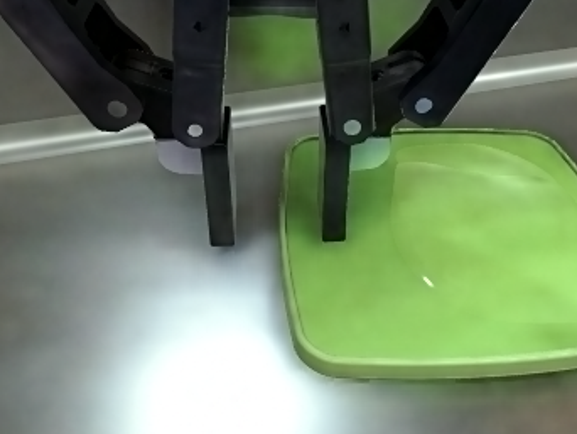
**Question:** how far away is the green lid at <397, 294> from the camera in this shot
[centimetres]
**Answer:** 17.9 centimeters

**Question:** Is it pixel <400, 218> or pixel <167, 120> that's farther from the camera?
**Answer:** Pixel <400, 218>

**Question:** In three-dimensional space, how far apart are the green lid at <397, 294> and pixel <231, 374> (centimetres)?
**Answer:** 4.9 centimeters

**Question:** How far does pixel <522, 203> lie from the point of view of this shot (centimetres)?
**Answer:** 20.5 centimeters

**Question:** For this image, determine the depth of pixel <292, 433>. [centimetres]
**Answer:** 15.6 centimeters

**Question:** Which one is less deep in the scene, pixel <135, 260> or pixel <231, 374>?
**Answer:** Pixel <231, 374>

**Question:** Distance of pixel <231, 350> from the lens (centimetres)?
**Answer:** 17.4 centimeters

